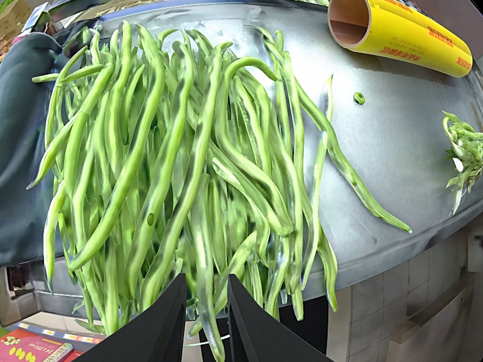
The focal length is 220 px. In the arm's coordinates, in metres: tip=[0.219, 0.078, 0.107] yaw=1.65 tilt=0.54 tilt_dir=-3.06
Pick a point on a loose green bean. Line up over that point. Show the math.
Loose green bean: pixel (200, 246)
Spot straight below the gripper: (207, 273)
Offset right in the picture ~ -0.005 m
Offset up in the picture ~ 0.015 m
Picture right, in the arm's axes = (cos(yaw), sin(yaw)) = (cos(1.65), sin(1.65)) = (-0.079, 0.997)
Picture up, in the arm's axes = (-sin(yaw), cos(yaw)) = (-0.997, -0.079)
Move = offset right * picture right + offset up * picture up = -0.005 * (-0.079, 0.997) + 0.015 * (-0.997, -0.079) = (-0.015, -0.006) m
Goal = tip + move = (0.219, 0.078) + (-0.015, -0.006) = (0.204, 0.072) m
Distance to move = sqrt((-0.015)**2 + (-0.006)**2) = 0.016 m
Already lined up (within 0.02 m)? 0.016 < 0.02, so yes
